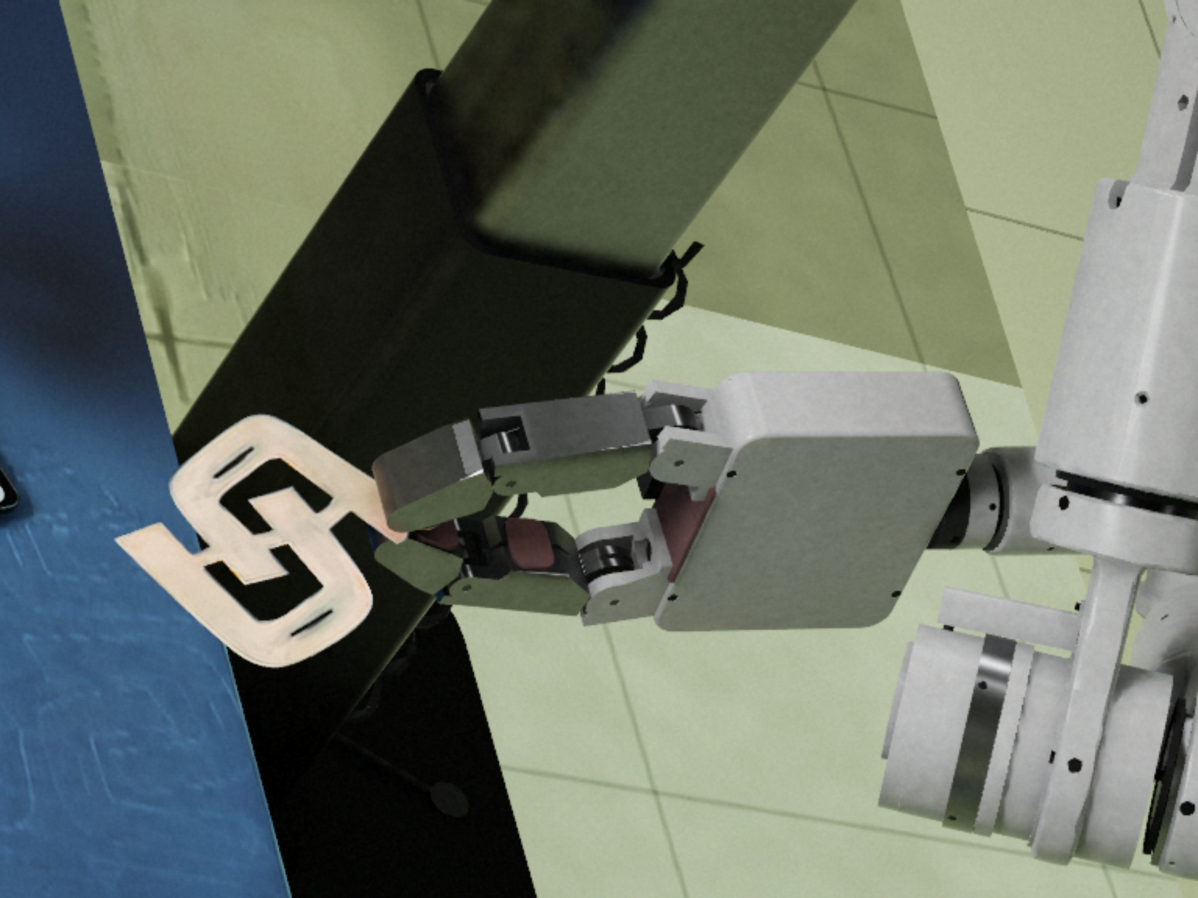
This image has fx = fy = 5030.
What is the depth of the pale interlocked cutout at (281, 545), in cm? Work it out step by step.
Real size ≈ 11.5 cm
Opposite edges: (185, 461), (364, 618)
Size in pixels = √((364 − 185)² + (618 − 461)²) = 238 px
Depth = focal length × real size / size in pixels = 5030 × 11.5 / 238 = 243.0 cm
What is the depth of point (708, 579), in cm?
242.9
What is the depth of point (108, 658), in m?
2.45
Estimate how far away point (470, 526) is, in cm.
240.6
